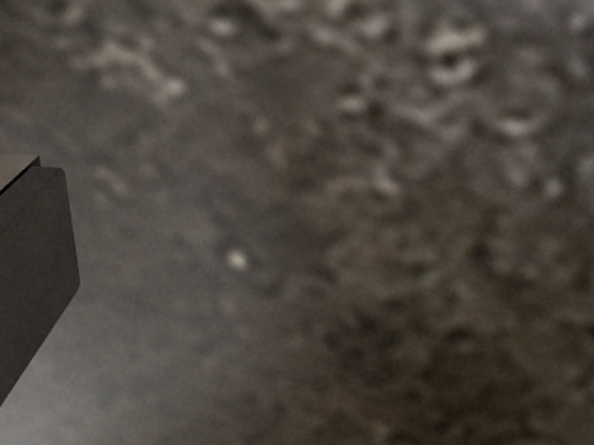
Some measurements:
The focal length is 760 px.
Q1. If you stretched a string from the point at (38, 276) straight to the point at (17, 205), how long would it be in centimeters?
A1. 0.8 cm

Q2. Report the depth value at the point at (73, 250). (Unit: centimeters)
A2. 8.1 cm

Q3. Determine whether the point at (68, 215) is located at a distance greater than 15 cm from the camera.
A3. no

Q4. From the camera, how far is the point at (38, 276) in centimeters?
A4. 7.2 cm

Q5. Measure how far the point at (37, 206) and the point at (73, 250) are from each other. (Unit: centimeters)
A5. 1.1 cm

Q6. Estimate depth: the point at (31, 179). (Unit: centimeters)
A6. 7.4 cm

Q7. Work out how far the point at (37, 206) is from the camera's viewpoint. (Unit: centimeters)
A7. 7.1 cm

